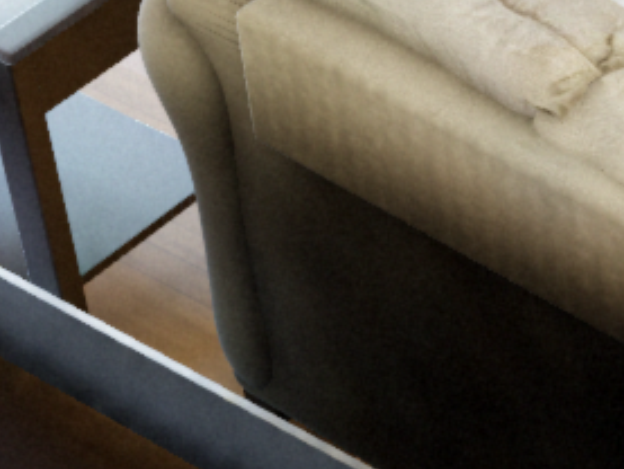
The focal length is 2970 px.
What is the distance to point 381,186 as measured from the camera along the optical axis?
3.488 meters

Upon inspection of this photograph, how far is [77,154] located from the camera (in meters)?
4.425

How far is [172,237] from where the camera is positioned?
4504 mm

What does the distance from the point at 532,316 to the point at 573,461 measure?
21.4cm

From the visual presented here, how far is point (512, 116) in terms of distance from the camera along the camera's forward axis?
3.316 metres

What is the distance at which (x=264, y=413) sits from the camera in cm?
391.5

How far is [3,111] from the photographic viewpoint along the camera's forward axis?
3.971m

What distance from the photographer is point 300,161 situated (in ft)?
11.795

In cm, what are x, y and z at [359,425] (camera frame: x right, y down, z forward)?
(6.2, 25.2, 391.9)

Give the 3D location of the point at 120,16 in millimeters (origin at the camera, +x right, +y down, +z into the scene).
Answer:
(-258, -293, 4039)

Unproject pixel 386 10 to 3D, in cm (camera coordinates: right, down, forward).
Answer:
(8.6, -25.7, 341.6)

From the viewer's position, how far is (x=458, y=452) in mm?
3771

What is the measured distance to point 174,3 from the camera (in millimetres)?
3696
